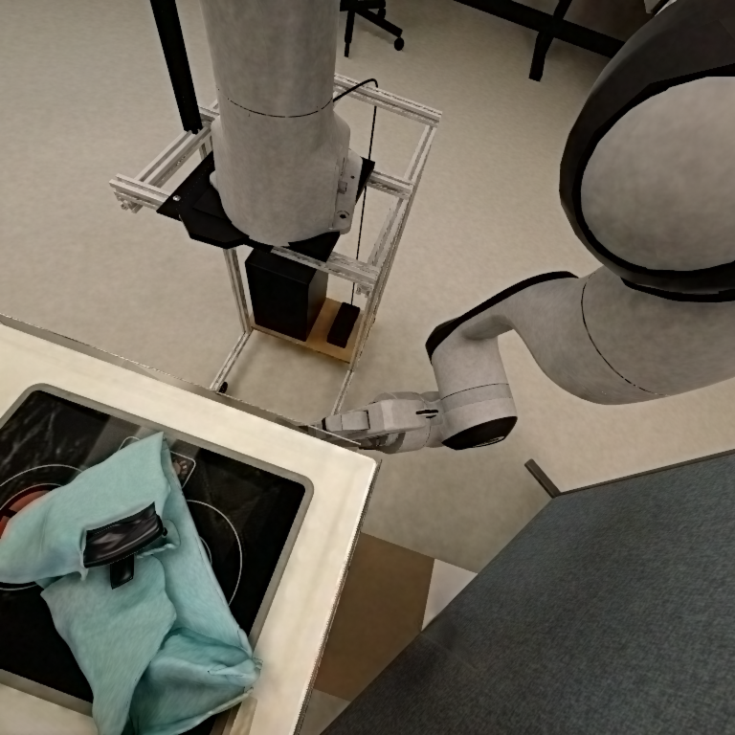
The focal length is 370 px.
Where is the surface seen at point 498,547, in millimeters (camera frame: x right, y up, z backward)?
(355, -490, -1006)

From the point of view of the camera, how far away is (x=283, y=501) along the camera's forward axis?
333 mm

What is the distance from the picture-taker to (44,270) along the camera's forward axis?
3.787 ft

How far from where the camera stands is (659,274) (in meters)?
0.156

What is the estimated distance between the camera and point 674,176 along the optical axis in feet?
0.407

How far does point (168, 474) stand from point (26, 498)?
0.109 meters

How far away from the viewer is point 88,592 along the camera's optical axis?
269 millimetres

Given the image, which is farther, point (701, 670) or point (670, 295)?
point (701, 670)

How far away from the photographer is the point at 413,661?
773mm

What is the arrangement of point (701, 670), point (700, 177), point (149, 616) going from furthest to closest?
point (701, 670), point (149, 616), point (700, 177)

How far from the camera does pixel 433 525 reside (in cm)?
100.3

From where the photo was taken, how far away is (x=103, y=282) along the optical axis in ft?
3.837

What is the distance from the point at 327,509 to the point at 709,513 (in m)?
0.586

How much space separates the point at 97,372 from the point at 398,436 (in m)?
0.350

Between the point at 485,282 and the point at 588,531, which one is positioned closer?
the point at 588,531

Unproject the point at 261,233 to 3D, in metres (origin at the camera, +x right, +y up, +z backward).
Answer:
(-0.123, 0.157, -0.431)

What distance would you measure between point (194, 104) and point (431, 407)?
548mm
